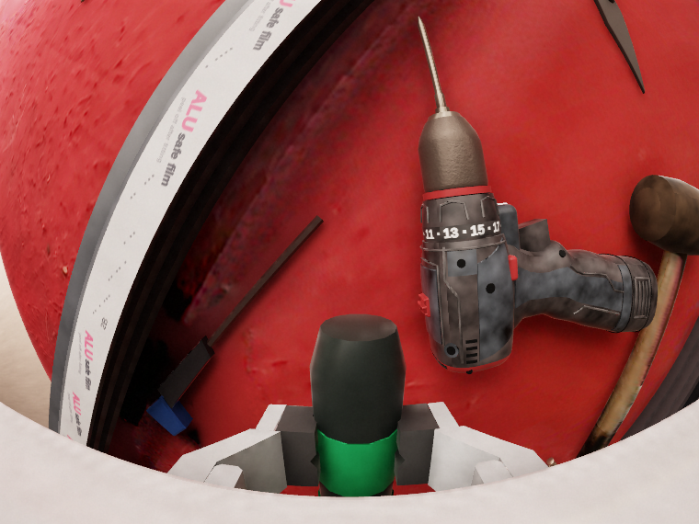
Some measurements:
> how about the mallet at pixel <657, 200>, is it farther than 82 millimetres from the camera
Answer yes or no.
yes
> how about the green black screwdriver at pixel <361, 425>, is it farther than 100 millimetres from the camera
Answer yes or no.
no
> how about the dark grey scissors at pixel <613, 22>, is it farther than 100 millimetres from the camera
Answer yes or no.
yes
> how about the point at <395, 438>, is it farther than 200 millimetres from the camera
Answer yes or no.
no
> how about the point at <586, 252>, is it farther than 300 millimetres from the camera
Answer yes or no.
no
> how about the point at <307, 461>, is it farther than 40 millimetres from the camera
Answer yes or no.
yes
